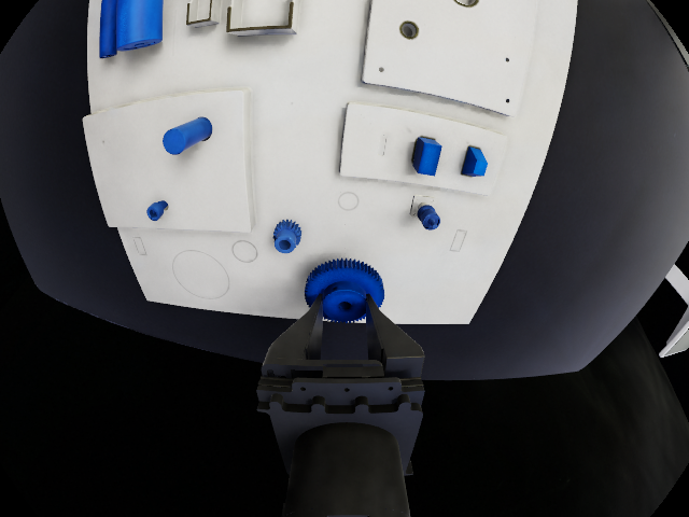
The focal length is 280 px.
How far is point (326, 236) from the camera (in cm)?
22.2
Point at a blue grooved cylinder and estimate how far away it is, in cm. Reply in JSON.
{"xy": [425, 210], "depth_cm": 19.0}
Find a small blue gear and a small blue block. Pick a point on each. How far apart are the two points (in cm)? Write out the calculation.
Small blue gear: pixel (290, 236), depth ≈ 20.0 cm
Small blue block: pixel (475, 161), depth ≈ 16.1 cm
Difference in the image plane ≈ 13.5 cm
Depth difference = 20.0 - 16.1 = 3.9 cm
Total distance = √(difference in the image plane² + depth difference²) = √(13.5² + 3.9²) = 14.1 cm
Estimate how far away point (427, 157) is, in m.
0.16
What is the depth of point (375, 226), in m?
0.22
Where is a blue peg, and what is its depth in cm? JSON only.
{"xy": [172, 139], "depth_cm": 12.2}
